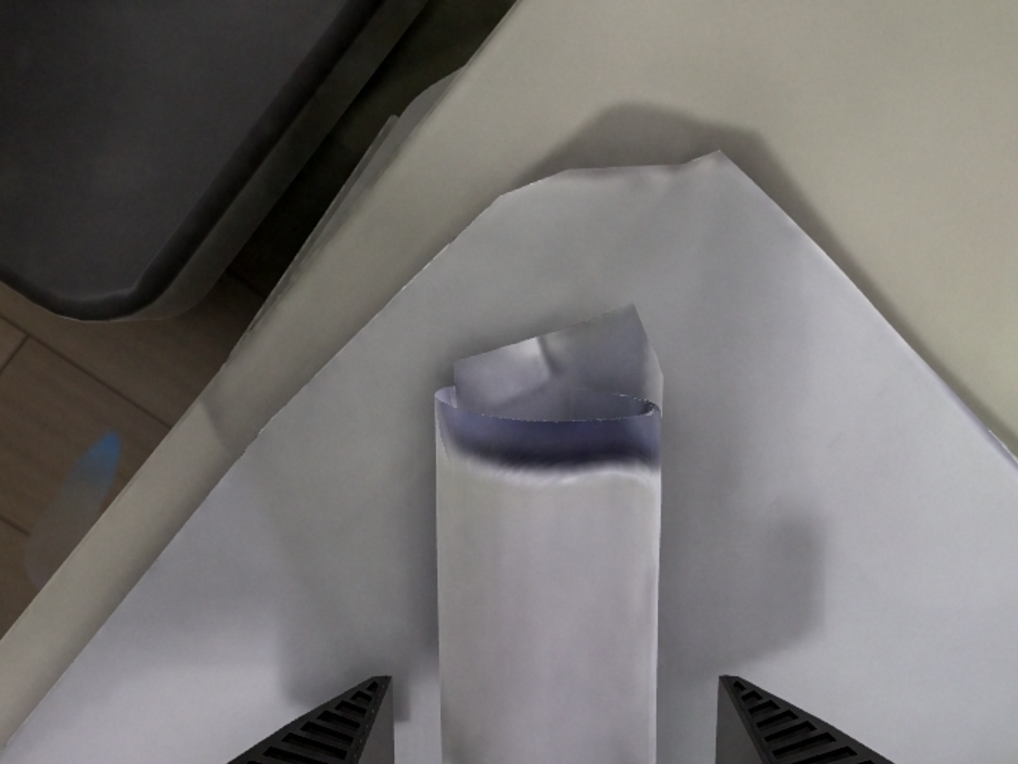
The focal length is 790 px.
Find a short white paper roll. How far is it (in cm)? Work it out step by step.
Pixel: (508, 731)
Opposite edges: (437, 580), (657, 580)
Size in pixels = 657 - 437 = 220 px
Real size ≈ 4.5 cm
Distance from the camera = focal length · real size / size in pixels = 790 · 4.5 / 220 = 16.2 cm
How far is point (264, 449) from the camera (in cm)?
18.3
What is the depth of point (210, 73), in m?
0.606
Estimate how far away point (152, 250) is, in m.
0.614
